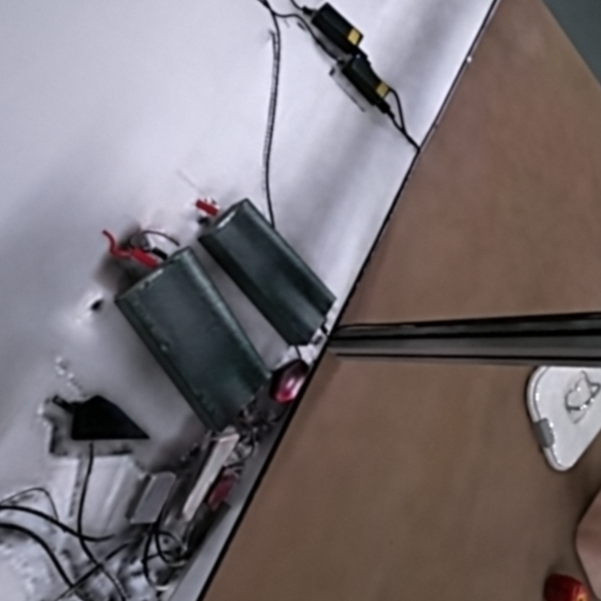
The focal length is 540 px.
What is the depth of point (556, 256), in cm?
136.1
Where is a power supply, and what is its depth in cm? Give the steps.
Location: (239, 226)
Edges: (219, 217), (318, 328)
Size in pixels = sqrt((318 - 219)^2 + (328 - 217)^2) = 149 px
Real size ≈ 23.6 cm
Depth = focal length * real size / size in pixels = 540 * 23.6 / 149 = 85.5 cm
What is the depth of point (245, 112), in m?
0.914
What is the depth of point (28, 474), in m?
0.659
